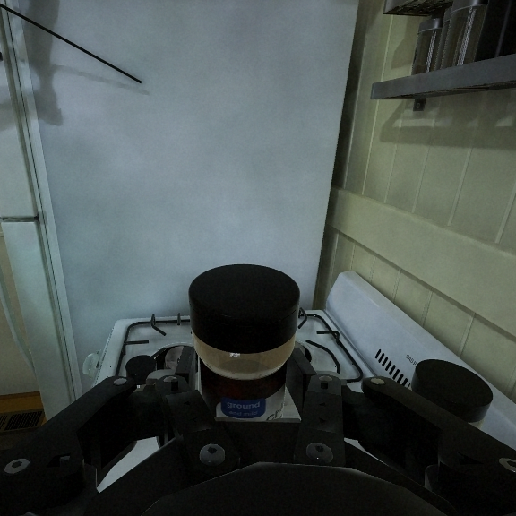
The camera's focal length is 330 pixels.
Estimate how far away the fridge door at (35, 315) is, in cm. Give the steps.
Physical span ≈ 11.7 cm
Edge pixels: (7, 321), (56, 312)
Span in pixels = √((56 − 7)² + (321 − 312)²) = 50 px
Distance = focal length × physical span ÷ span in pixels = 330 × 11.7 ÷ 50 = 77.2 cm
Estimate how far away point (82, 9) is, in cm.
57.9
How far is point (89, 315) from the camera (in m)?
0.801
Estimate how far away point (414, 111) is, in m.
0.592
